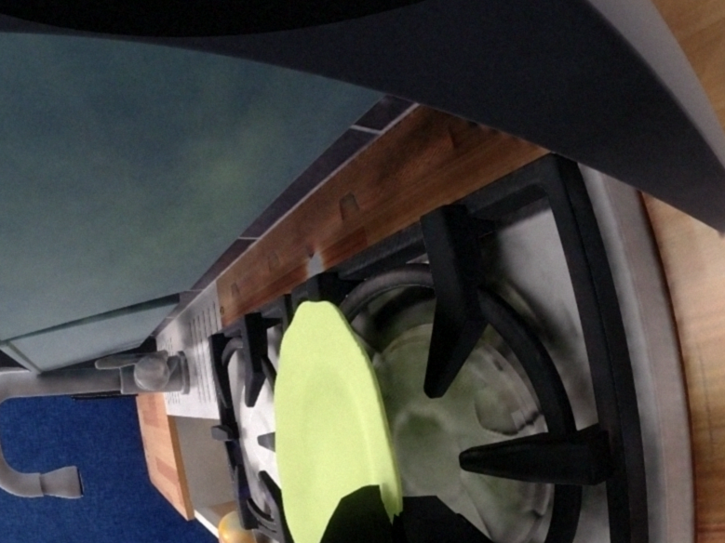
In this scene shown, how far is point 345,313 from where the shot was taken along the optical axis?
0.510 feet

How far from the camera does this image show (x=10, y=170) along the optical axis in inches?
2.58

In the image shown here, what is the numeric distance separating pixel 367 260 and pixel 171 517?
1028 mm

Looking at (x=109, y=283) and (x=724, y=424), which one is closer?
(x=724, y=424)

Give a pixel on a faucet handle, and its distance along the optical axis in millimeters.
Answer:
(156, 370), 398 millimeters

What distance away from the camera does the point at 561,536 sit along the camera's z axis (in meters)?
0.085

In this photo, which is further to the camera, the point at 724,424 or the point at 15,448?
the point at 15,448

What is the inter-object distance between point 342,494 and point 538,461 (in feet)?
0.185

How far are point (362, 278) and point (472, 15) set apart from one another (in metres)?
0.153

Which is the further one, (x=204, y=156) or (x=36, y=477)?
(x=36, y=477)

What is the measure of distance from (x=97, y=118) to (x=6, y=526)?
1.096 meters

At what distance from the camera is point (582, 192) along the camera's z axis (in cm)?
9.5

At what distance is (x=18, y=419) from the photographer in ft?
2.422

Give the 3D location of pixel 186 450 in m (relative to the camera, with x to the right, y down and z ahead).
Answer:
(-0.255, 0.260, 0.578)

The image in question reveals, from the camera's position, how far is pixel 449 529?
6.5 cm

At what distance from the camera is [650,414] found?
0.083 m

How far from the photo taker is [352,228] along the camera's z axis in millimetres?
195

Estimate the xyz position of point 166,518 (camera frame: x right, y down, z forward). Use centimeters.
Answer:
(-45.7, 57.8, 86.4)
